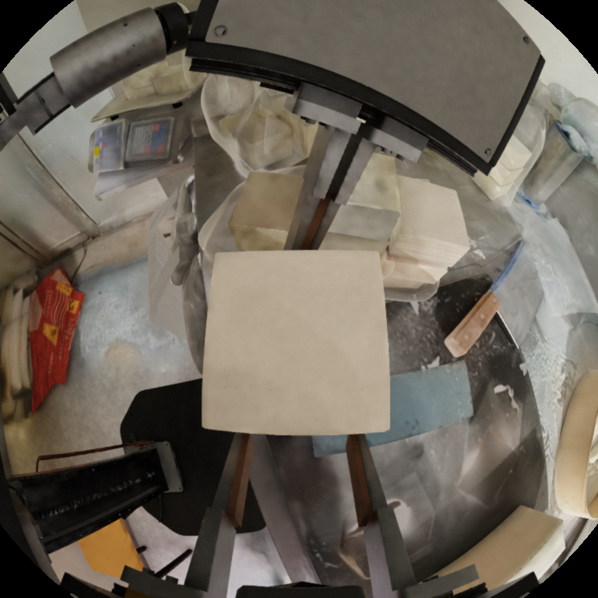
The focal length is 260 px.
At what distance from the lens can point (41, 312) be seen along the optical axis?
1086 millimetres

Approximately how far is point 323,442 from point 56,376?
162.8 centimetres

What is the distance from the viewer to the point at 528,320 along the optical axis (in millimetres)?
285

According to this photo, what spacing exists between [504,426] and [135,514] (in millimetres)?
1490

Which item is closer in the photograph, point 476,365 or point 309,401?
point 309,401

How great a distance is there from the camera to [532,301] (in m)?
0.30

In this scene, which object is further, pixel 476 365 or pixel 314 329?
pixel 476 365

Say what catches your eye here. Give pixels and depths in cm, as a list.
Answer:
- translucent plastic bag (159,294): 39.8 cm
- red packaging (54,304): 111.8 cm
- cleaver (516,305): 29.1 cm

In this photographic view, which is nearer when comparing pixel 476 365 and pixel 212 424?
pixel 212 424

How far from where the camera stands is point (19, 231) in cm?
82.9

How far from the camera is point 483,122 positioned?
0.07m

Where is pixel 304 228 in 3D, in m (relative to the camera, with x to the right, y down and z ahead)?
(0.003, -0.035, 0.124)

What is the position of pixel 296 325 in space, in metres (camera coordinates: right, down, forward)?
(-0.001, 0.010, 0.102)

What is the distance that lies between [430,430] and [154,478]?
767 millimetres

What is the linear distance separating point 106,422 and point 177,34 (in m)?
1.46

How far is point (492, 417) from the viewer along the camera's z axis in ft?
0.78

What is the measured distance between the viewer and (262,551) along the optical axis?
0.74 m

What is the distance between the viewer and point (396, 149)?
0.09 m
